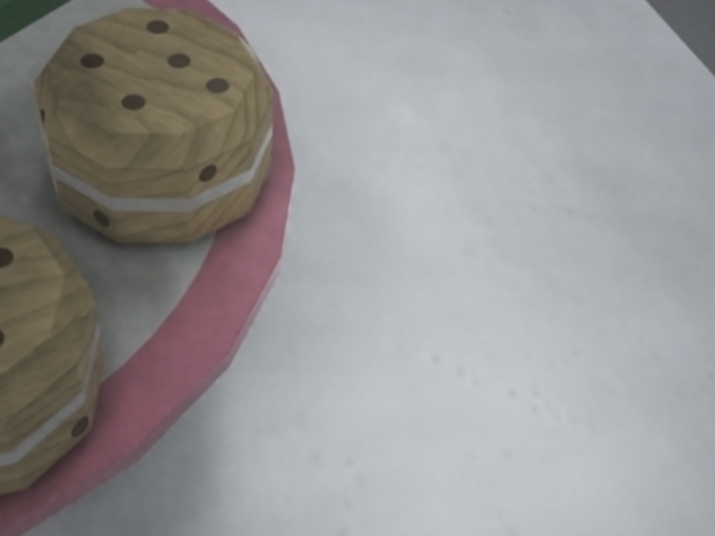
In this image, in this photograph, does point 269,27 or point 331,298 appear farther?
point 269,27

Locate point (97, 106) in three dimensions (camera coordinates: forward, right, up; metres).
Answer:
(0.217, -0.054, 0.033)

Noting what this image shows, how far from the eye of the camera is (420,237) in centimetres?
33.8

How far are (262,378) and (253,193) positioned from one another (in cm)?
7.5

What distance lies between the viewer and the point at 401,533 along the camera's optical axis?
270mm

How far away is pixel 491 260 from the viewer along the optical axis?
335mm

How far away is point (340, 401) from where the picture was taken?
0.967ft

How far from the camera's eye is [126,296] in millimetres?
226

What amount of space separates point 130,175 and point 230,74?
32 mm

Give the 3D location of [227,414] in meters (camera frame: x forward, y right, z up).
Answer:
(0.289, -0.036, -0.041)

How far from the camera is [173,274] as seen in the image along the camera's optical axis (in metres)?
0.23

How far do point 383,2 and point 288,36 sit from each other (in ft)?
0.15

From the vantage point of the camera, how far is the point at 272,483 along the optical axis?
276mm

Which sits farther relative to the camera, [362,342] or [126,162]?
[362,342]

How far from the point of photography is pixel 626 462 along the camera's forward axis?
11.43 inches

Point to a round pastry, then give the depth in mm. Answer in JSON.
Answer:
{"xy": [143, 164], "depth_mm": 215}

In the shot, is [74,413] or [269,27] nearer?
[74,413]

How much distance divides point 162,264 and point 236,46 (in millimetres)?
51
